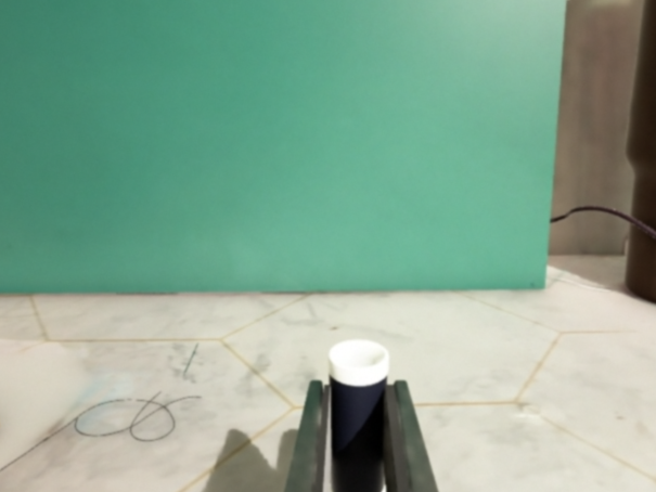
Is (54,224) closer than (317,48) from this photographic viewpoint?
No

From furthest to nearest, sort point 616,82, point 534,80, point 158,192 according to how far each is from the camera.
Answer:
point 616,82 > point 158,192 > point 534,80

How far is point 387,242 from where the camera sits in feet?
1.306

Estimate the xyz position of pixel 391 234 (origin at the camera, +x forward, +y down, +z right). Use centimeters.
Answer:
(39.7, -0.9, 5.0)

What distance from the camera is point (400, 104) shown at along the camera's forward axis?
0.381m

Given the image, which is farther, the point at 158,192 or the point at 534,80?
the point at 158,192

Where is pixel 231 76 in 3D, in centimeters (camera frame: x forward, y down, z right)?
(38.4, -12.5, -7.1)

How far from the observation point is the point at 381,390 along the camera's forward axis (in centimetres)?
16.0

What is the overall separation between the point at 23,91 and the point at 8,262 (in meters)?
0.132

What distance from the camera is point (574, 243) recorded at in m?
0.475

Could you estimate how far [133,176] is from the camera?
40.0 cm

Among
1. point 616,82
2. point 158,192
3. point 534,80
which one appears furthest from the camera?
point 616,82

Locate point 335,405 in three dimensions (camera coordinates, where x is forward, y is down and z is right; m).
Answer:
(0.163, 0.050, 0.002)

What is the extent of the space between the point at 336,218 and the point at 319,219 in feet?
0.044

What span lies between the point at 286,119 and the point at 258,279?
124mm

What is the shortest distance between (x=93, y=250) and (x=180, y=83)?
0.477 ft

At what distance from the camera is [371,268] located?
40.2 cm

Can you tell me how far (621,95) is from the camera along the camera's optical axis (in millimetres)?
436

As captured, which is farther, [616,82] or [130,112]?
[616,82]

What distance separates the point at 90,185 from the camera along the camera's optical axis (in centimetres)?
40.2

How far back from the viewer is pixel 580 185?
1.508 ft

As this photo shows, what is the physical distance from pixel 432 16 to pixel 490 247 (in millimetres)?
176

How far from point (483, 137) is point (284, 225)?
0.164m
